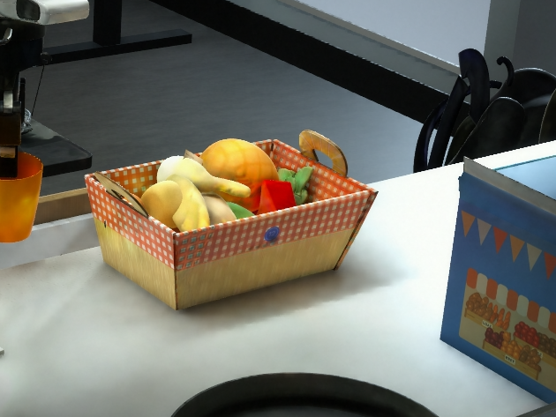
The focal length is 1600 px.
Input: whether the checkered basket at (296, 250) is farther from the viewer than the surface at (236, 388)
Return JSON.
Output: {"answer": true}
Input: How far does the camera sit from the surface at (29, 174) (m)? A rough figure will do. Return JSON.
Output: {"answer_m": 1.7}
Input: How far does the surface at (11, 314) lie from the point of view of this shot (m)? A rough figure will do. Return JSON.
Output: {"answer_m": 1.6}
